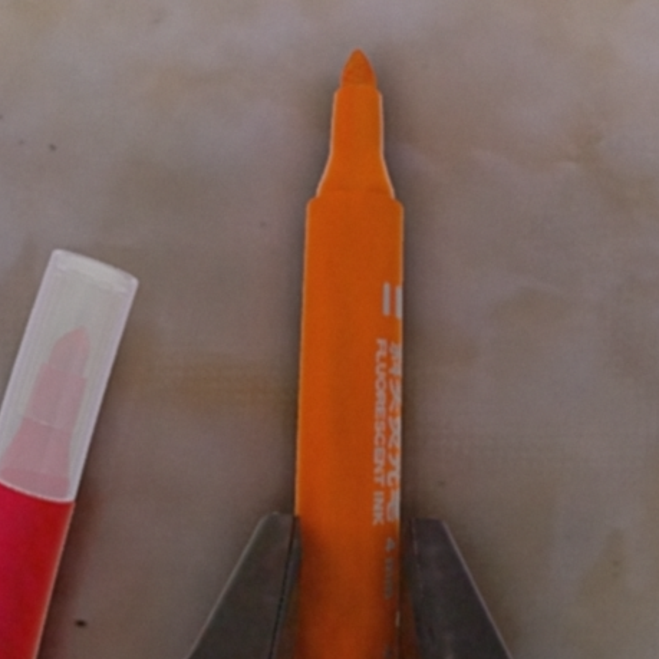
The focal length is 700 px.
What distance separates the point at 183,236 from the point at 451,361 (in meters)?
0.049

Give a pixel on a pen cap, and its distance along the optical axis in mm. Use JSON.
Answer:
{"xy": [58, 329], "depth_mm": 99}

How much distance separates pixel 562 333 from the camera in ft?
0.367

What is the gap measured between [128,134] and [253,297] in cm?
3.8

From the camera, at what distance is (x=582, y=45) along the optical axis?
11.9 centimetres

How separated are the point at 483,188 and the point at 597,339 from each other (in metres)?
0.032

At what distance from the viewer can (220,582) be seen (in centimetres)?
10.8

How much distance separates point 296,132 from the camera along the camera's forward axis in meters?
0.119

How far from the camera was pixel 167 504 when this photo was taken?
0.110m

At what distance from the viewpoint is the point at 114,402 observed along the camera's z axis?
113mm

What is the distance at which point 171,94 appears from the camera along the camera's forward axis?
0.396ft

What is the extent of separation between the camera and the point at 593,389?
0.361 feet

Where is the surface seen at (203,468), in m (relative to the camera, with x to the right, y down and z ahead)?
(-0.020, 0.023, 0.111)

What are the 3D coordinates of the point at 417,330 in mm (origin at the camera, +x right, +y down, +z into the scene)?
(14, 0, 113)

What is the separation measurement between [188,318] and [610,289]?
2.79 inches
